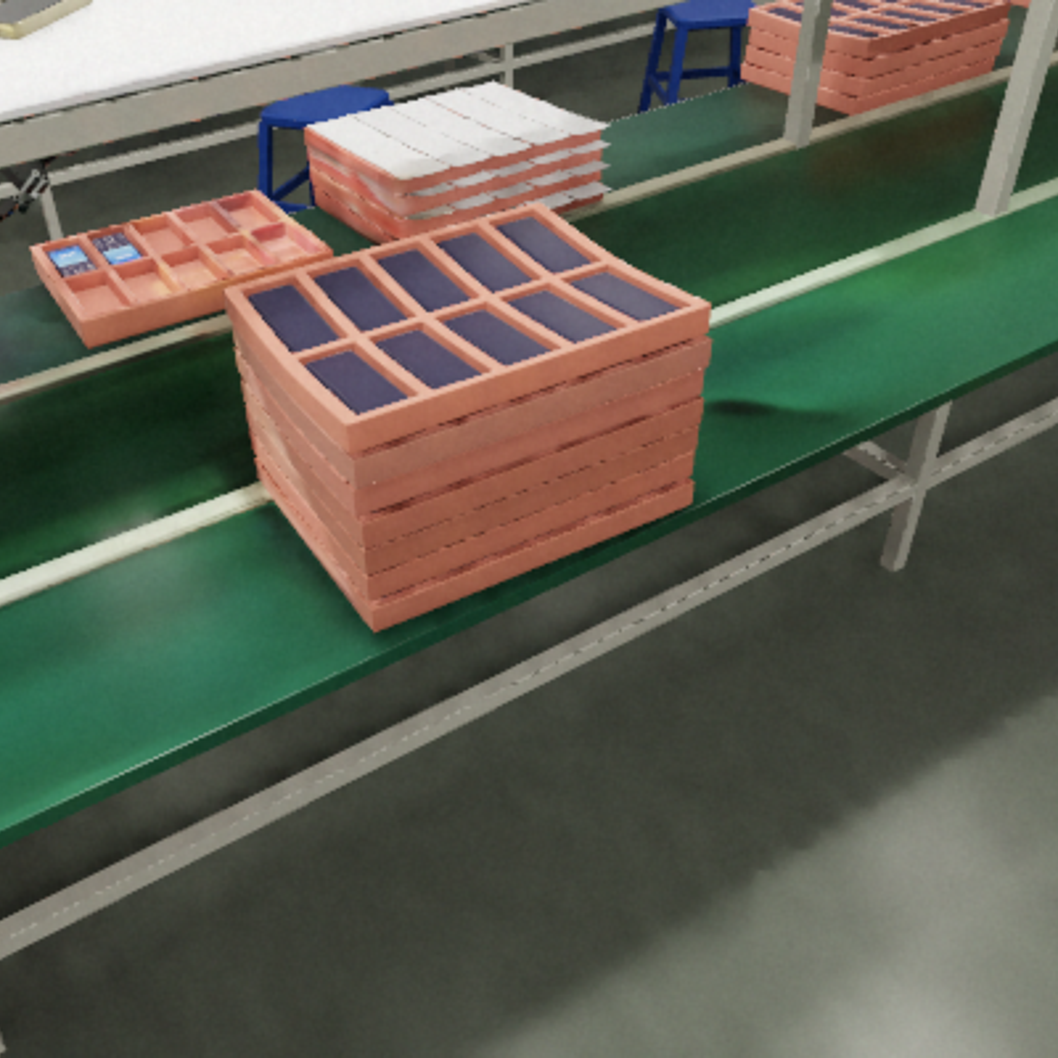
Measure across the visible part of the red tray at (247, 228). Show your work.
Actual size ~ 40.4 cm
Edges: (56, 298), (309, 232)
Size in the image = sqrt((309 - 56)**2 + (298 - 232)**2) = 261 px
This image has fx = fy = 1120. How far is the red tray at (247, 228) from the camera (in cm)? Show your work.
Distance = focal length * actual size / size in the image = 1120 * 40.4 / 261 = 173.4 cm
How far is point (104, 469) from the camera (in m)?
1.38
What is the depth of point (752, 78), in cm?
233.6
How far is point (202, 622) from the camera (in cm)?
114.7
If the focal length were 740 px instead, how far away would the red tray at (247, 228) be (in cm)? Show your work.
Distance = focal length * actual size / size in the image = 740 * 40.4 / 261 = 114.5 cm
